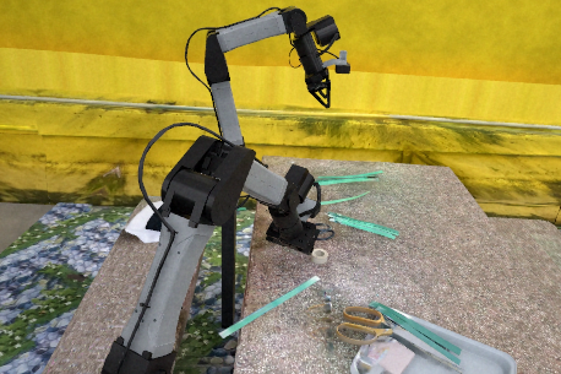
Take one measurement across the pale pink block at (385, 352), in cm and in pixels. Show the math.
True span ~ 7.8 cm
Edge pixels: (372, 343), (406, 368)
Apparent span = sqrt((406 - 372)**2 + (368 - 343)**2) = 42 px
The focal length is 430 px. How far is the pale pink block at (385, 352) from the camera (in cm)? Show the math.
Distance = focal length * true span / apparent span = 430 * 7.8 / 42 = 79.9 cm
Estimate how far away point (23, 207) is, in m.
2.35
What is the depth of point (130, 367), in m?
0.59
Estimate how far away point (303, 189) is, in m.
0.94
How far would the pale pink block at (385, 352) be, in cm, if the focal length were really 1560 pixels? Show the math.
Distance = focal length * true span / apparent span = 1560 * 7.8 / 42 = 289.7 cm
